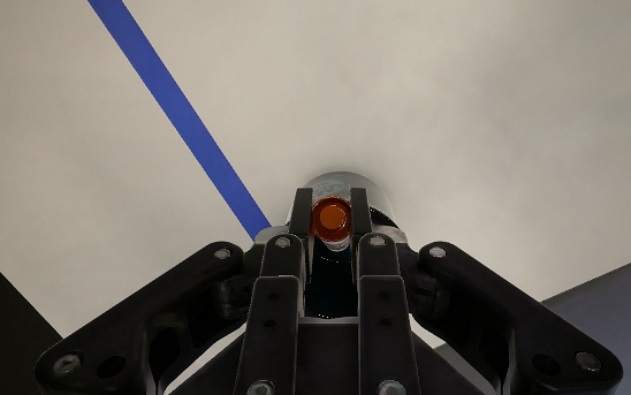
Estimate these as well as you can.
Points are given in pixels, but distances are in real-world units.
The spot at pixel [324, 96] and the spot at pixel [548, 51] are 18.8 centimeters apart.
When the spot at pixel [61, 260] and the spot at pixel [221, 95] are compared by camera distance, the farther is the spot at pixel [61, 260].
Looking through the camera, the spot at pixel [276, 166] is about 37.2 centimeters away.
